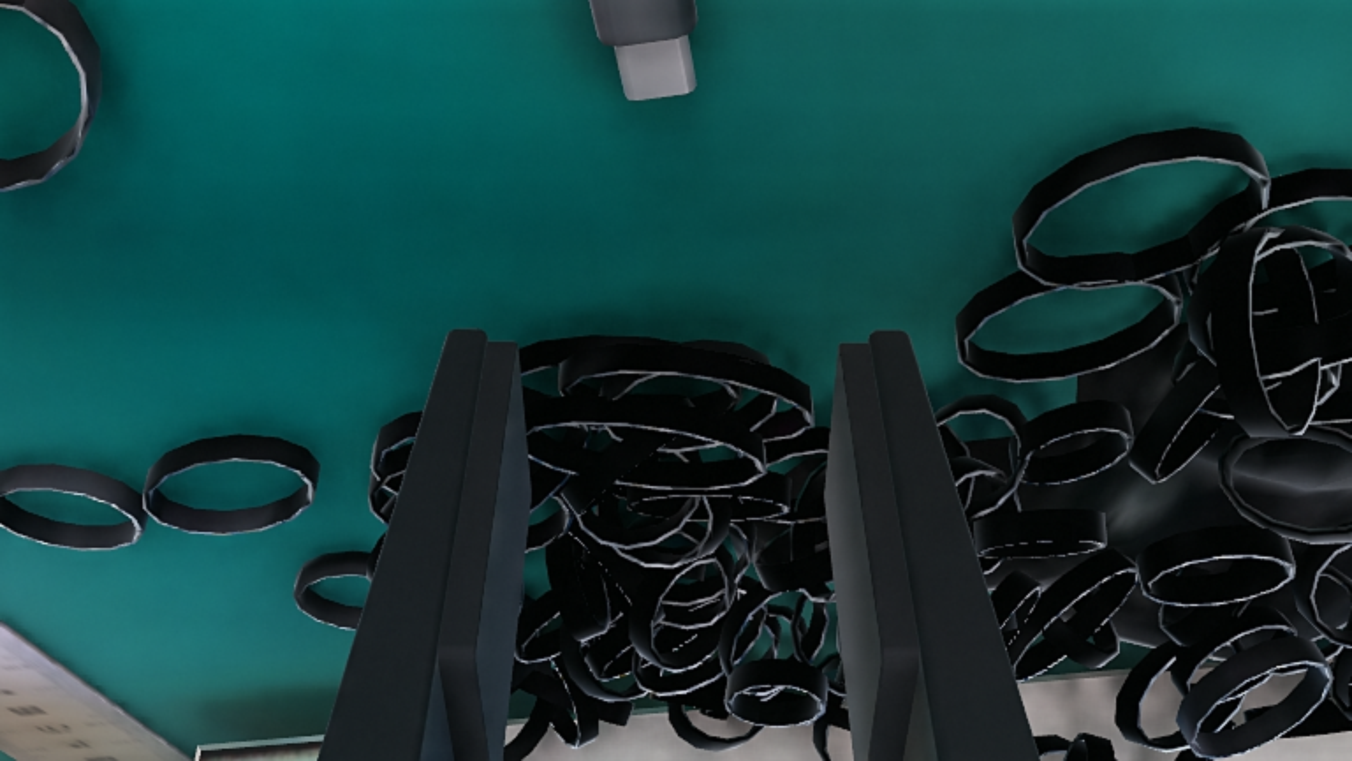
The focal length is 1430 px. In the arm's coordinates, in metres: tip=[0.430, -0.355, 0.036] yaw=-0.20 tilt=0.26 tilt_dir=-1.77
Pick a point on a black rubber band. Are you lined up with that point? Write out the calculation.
Black rubber band: pixel (312, 601)
Going straight down, the gripper lands at: (677, 194)
Offset right in the image ≈ -0.064 m
Offset up in the image ≈ -0.102 m
Image right, in the arm's axes = (cos(yaw), sin(yaw)) = (cos(-0.20), sin(-0.20)) = (0.980, -0.199)
Image up, in the arm's axes = (-sin(yaw), cos(yaw)) = (0.199, 0.980)
Move = offset right × image right + offset up × image up = -0.064 × (0.980, -0.199) + (-0.102) × (0.199, 0.980) = (-0.083, -0.087) m
Goal = tip + move = (0.430, -0.355) + (-0.083, -0.087) = (0.347, -0.442) m
Length of the move = √((-0.083)² + (-0.087)²) = 0.120 m
Lined up (within 0.02 m)? 0.120 ≥ 0.02, so no
